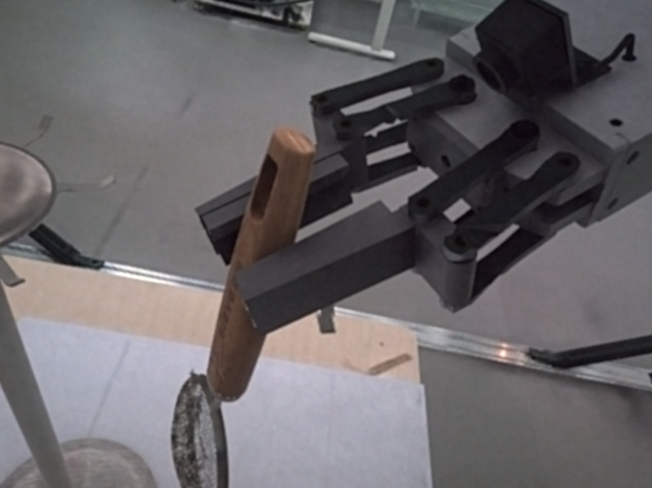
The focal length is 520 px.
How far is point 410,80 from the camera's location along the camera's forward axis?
209 millimetres

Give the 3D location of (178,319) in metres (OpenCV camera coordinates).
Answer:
(-0.194, 0.100, 0.686)

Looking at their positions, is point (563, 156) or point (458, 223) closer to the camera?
point (563, 156)

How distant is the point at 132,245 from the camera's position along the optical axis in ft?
5.21

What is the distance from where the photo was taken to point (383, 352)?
0.71m

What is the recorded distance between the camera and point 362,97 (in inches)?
8.15

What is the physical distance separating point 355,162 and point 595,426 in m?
1.53

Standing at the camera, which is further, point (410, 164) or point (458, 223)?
point (410, 164)

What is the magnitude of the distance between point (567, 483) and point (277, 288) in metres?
1.42

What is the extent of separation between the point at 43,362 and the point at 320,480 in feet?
1.09

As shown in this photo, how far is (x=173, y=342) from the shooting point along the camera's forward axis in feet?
2.10

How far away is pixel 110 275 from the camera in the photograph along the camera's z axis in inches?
28.26

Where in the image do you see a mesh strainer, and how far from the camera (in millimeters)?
[263,232], 166 millimeters

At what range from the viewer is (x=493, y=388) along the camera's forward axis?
4.784ft

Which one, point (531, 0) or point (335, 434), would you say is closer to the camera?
point (531, 0)

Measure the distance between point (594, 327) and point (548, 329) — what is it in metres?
0.19

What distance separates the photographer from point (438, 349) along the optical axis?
1522 millimetres

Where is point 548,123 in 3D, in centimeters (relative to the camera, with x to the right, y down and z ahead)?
(8.1, -4.4, 18.6)
